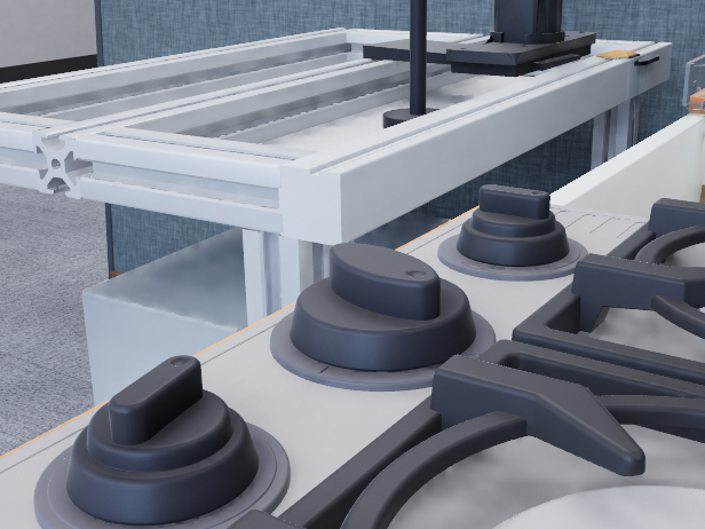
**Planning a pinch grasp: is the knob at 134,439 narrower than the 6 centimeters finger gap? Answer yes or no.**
yes

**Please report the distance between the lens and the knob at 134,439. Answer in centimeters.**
16.9 centimeters

